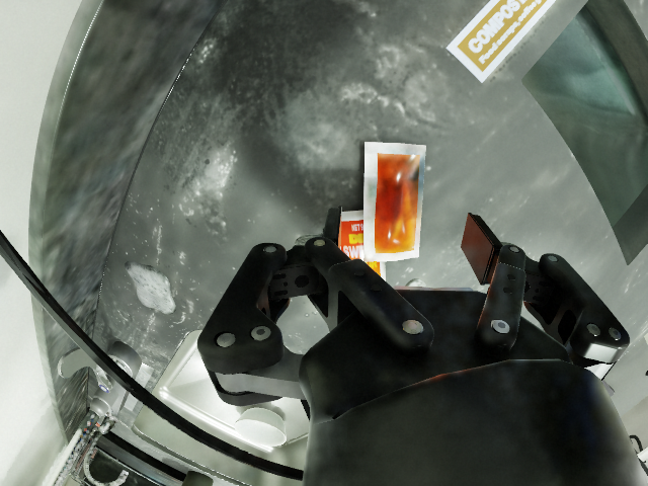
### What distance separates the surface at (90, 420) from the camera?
30.0 cm.

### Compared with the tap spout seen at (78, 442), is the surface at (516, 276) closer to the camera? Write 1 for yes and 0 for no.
1

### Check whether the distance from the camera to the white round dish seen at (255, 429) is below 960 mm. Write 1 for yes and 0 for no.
1

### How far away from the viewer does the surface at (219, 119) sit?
The depth is 19.3 cm.

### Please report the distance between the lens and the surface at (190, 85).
About 18.2 cm from the camera.

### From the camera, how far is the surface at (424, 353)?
It's roughly 7.3 cm from the lens.

